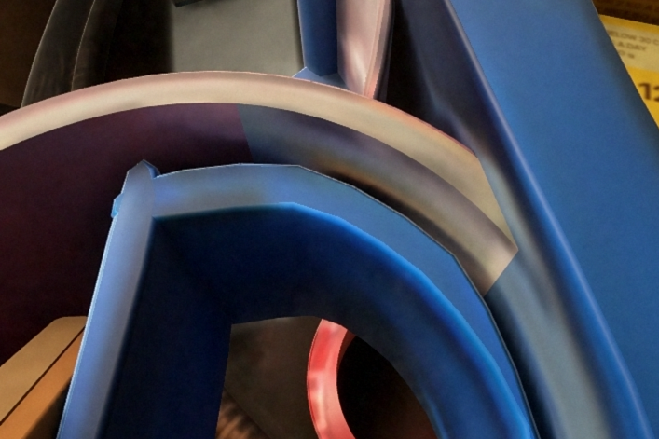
How far off is the red tape roll @ <328, 349> from the hand's fingertips?
A) 16.0 cm B) 8.4 cm
-> A) 16.0 cm
